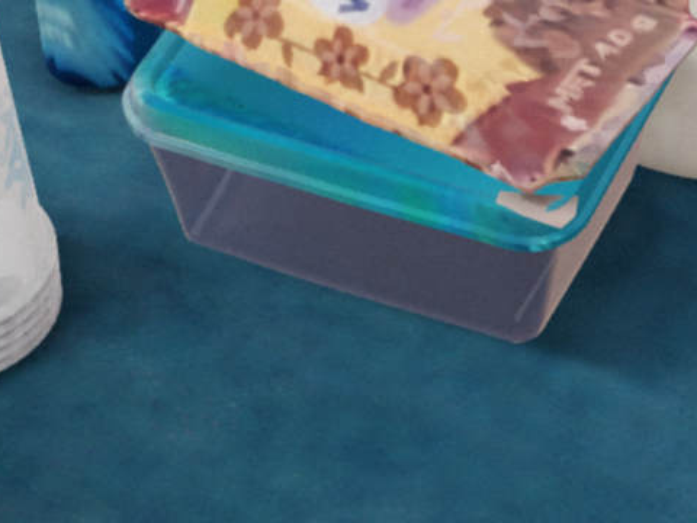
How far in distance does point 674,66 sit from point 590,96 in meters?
0.03

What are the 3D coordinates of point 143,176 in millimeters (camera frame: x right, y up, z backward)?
(-63, 26, -898)

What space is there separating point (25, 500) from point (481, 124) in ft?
0.53

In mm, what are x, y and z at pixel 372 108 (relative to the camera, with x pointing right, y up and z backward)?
(7, 42, -807)

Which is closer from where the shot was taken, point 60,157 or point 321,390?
point 321,390

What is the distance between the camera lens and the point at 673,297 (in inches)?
33.55

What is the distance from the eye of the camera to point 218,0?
834 millimetres

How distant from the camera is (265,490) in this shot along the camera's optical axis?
31.36 inches

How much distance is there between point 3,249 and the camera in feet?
2.68

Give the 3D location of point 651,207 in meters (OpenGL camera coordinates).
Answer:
(0.092, 0.016, -0.883)

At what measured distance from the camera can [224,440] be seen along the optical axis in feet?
2.66

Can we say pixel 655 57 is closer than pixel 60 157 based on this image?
Yes

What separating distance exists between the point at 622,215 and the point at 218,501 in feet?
0.55

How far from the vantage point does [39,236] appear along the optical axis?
32.87 inches

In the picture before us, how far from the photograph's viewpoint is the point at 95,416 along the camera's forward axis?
820mm

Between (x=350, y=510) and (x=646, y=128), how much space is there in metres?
0.17

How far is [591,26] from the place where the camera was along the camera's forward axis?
82.2cm

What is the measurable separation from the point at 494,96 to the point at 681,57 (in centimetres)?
6.1

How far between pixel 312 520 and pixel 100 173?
16.3 cm

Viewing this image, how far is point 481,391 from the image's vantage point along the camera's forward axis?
0.82 meters
